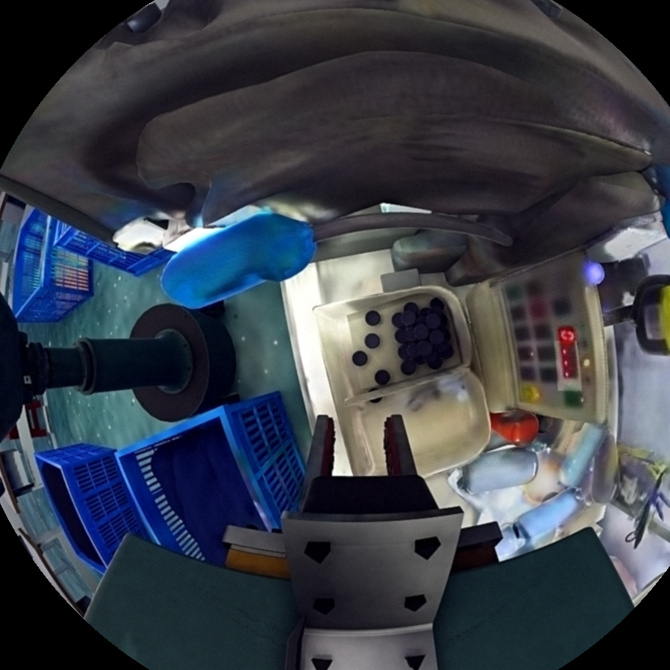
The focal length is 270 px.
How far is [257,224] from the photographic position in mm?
97

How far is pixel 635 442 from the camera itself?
23.2 centimetres

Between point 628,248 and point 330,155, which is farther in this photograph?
point 628,248

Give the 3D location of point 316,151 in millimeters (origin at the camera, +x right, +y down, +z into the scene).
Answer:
(-6, -52, 65)

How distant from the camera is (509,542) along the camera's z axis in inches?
10.04

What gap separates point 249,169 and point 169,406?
3.629 feet

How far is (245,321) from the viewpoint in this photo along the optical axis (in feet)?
3.783

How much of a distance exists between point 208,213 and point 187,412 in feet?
3.380

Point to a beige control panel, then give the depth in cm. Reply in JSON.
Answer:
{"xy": [542, 321], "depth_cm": 14.0}

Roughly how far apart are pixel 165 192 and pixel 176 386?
993 millimetres

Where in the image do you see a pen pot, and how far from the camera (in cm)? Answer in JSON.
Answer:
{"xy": [627, 462], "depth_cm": 22.2}

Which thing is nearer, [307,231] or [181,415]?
[307,231]

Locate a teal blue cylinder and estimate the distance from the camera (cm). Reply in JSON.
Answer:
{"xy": [567, 475], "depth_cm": 26.2}

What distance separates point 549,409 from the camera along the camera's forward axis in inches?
5.50

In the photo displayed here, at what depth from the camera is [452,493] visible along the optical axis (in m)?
0.317

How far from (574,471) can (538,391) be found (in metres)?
0.296

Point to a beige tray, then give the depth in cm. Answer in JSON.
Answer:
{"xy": [456, 412], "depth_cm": 24.5}

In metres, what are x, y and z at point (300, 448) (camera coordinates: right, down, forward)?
(-0.156, 0.495, 1.099)

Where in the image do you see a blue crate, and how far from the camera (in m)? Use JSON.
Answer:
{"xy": [251, 492], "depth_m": 0.625}

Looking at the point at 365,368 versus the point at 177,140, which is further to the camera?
the point at 365,368

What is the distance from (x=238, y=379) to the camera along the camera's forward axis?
3.769 ft

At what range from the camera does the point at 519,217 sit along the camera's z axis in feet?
0.406
